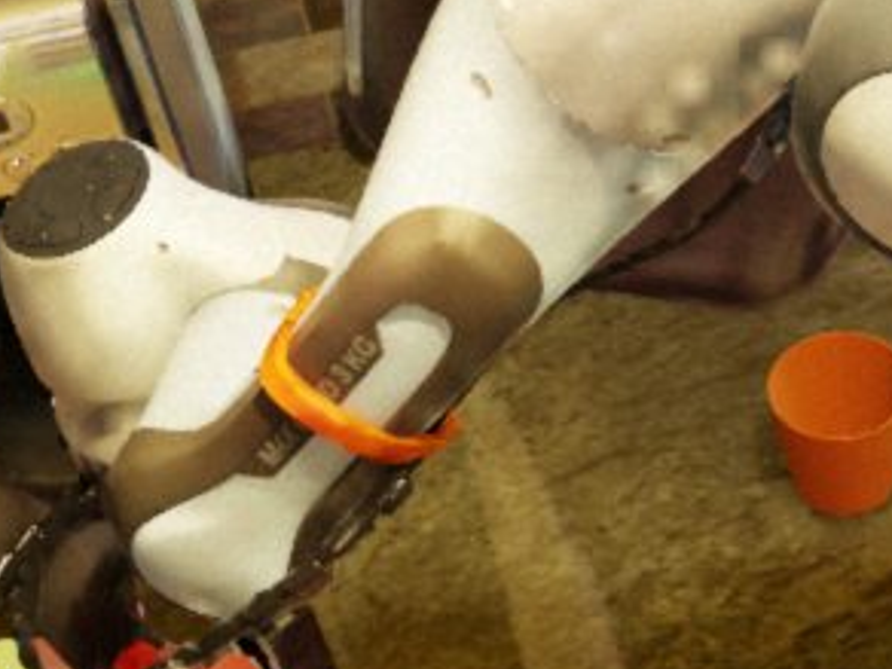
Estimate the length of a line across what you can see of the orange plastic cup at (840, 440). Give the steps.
Actual size: about 10.1 cm
Opposite edges: (840, 333), (840, 516)
Size in the image = 516 - 333 = 183 px
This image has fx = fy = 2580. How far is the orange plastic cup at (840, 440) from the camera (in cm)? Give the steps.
Distance from the camera = focal length * actual size / size in the image = 2580 * 10.1 / 183 = 142.4 cm
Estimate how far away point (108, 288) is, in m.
1.052
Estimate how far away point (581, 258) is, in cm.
88.8
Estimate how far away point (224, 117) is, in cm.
162.9
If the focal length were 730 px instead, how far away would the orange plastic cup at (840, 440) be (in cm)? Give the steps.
Distance from the camera = focal length * actual size / size in the image = 730 * 10.1 / 183 = 40.3 cm
